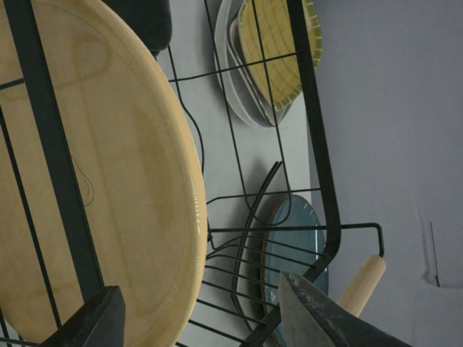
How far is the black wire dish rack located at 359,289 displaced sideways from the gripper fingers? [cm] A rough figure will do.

Right: 12 cm

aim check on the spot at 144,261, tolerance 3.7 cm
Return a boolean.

False

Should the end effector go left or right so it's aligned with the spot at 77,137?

Left

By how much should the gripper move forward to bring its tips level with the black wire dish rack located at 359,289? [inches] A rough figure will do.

5 in

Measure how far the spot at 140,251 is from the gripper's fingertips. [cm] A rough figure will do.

11 cm

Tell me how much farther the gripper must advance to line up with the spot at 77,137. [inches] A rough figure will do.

5 in

